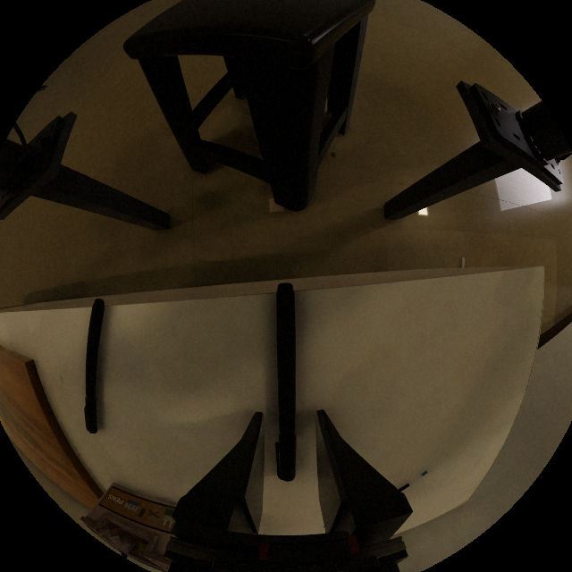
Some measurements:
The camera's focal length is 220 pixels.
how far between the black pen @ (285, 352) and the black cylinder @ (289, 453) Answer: 7 centimetres
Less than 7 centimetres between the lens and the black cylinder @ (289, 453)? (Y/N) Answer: N
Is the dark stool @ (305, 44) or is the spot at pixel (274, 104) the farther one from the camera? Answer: the spot at pixel (274, 104)
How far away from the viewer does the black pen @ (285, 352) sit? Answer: 11 centimetres
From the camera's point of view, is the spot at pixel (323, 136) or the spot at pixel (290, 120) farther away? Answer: the spot at pixel (323, 136)
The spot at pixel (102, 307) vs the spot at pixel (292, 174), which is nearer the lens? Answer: the spot at pixel (102, 307)
